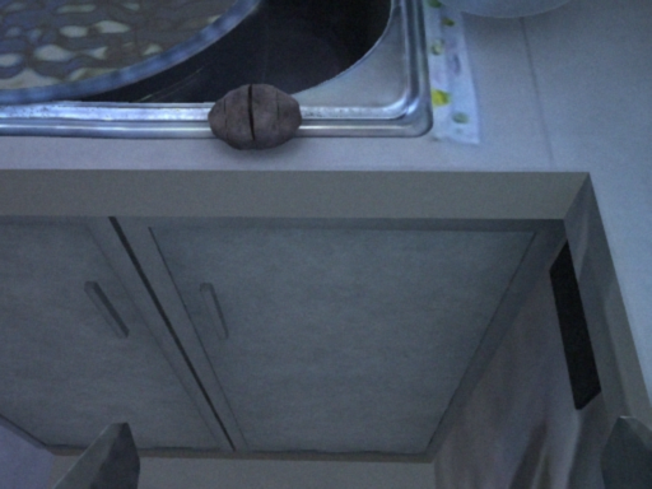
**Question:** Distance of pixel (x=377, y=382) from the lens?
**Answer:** 69.6 centimeters.

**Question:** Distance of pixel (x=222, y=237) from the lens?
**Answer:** 44.7 centimeters.

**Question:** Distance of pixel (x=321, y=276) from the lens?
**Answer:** 49.3 centimeters.

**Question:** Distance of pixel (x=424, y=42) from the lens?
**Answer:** 41.8 centimeters.

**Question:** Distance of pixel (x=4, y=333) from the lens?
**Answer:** 60.1 centimeters.

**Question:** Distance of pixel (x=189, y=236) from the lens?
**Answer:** 44.7 centimeters.

